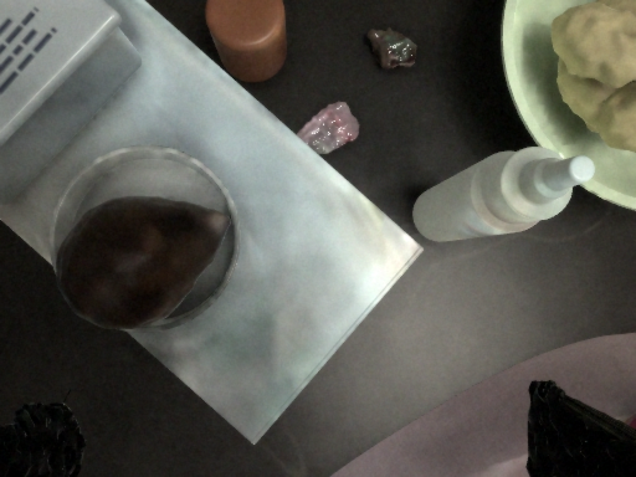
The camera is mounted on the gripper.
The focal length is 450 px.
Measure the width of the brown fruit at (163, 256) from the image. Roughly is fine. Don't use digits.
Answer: Four centimetres.
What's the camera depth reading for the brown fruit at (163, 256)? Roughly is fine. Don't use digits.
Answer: Thirteen centimetres.
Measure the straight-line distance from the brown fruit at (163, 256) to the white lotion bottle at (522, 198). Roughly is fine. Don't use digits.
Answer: Thirteen centimetres.
